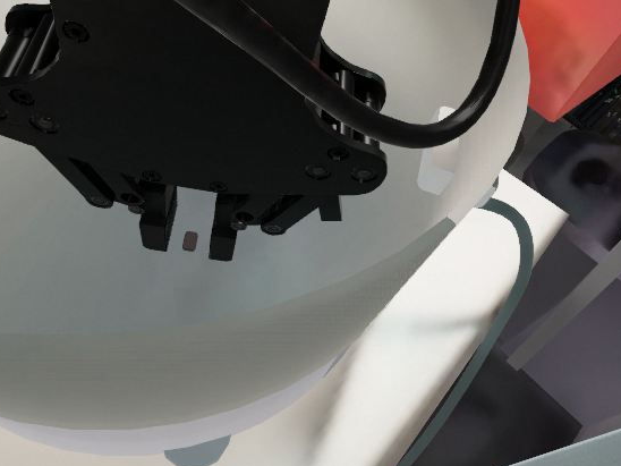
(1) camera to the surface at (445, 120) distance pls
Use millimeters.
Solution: 64 mm
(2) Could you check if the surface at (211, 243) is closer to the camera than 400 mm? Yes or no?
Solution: yes
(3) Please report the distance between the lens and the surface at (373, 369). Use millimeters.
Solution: 267 mm
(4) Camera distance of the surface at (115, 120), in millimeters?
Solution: 103 mm
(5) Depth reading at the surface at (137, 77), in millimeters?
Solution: 91 mm
